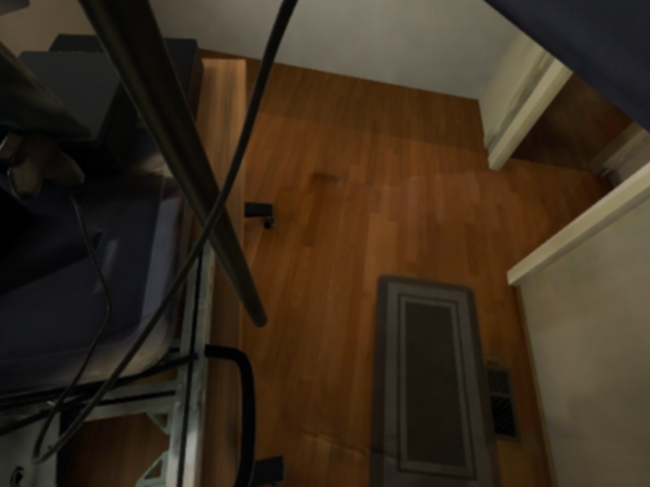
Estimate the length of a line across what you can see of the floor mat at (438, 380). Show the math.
Physical span ~ 51.6 cm
Opposite edges: (373, 380), (486, 380)
Apparent span = 486 - 373 = 113 px
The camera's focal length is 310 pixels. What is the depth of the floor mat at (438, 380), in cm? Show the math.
Distance from the camera = focal length * physical span / apparent span = 310 * 51.6 / 113 = 141.6 cm
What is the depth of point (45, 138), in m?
0.397
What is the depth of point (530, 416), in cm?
133.5
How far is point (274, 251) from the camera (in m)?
1.629
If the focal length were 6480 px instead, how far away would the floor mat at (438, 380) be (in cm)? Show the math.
Distance from the camera = focal length * physical span / apparent span = 6480 * 51.6 / 113 = 2959.0 cm
